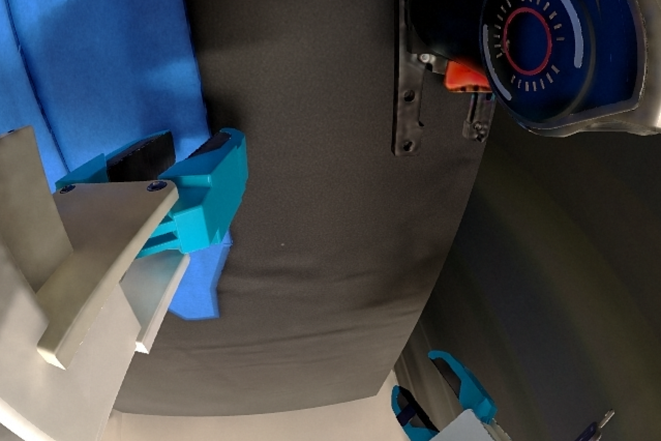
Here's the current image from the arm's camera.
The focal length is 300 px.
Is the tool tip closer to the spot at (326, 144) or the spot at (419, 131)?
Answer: the spot at (326, 144)
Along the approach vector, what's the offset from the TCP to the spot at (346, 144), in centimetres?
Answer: 4.3 cm
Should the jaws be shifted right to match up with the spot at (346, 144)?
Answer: yes
